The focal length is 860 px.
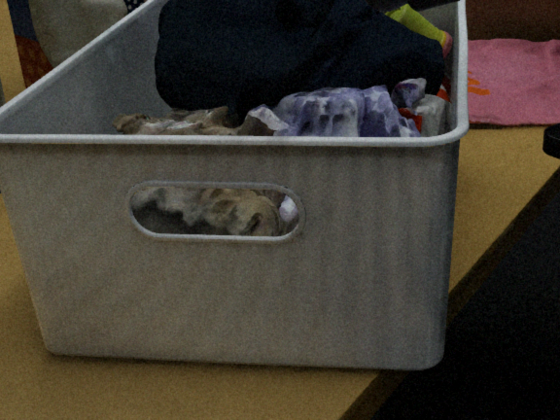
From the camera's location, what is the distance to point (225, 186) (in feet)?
1.64

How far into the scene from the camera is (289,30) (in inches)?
29.41

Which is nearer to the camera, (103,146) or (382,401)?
(103,146)

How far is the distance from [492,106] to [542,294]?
1.14 meters

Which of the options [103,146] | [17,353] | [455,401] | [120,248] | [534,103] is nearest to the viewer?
[103,146]

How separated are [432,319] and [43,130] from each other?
29.3 cm

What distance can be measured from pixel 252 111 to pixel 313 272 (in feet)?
0.60

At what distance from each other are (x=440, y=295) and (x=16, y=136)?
0.27 metres

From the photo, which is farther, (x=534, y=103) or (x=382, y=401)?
(x=534, y=103)

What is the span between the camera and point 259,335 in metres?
0.55

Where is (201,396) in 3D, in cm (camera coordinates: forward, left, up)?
(54.2, 4.9, -11.6)

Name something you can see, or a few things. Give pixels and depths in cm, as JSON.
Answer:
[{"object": "white plastic bin", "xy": [91, 260], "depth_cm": 54.4}]

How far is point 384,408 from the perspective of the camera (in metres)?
1.66

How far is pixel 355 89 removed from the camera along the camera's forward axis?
67.1 centimetres

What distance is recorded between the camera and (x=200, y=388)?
549 mm

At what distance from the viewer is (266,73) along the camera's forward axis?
662mm

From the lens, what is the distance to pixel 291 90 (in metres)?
0.67

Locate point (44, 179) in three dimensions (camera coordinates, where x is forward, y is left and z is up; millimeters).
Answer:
(522, 140, 18)
